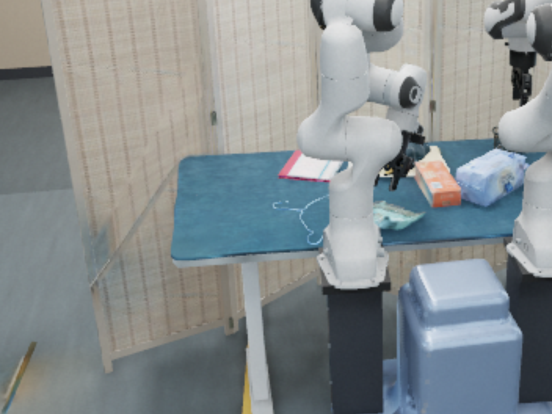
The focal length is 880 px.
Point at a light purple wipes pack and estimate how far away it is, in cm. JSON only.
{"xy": [488, 170], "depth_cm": 257.4}
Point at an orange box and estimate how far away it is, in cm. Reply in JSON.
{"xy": [439, 181], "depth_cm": 263.3}
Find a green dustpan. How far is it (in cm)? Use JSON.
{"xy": [397, 220], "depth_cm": 243.7}
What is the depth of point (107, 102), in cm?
275.3
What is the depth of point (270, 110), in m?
3.152
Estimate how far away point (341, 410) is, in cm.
240.4
